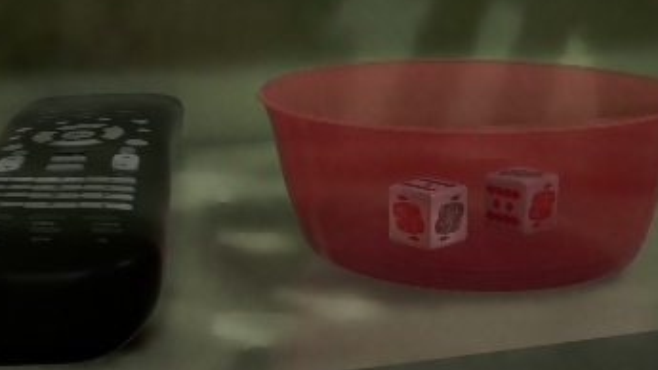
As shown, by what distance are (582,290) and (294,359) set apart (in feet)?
0.296

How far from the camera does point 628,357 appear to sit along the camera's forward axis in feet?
1.107

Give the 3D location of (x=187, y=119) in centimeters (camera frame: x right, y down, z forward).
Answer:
(-5.4, -2.5, 54.9)

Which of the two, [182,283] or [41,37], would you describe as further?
[41,37]

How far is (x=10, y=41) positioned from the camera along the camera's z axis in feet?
1.709

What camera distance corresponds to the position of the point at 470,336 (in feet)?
1.097

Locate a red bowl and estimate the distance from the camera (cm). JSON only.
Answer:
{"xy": [584, 180], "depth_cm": 34.7}

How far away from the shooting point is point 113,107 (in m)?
0.448

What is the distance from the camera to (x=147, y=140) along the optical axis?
407 mm

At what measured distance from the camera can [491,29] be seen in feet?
1.925

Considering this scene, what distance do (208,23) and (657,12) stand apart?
199mm

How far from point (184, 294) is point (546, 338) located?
0.094m

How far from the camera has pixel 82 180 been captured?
0.362 m

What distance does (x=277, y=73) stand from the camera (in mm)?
558

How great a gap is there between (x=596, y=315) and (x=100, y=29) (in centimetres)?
25.2

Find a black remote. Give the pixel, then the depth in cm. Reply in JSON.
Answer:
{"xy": [63, 271], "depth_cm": 30.9}

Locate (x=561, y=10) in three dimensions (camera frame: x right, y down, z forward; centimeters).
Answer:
(9.7, -7.3, 59.6)
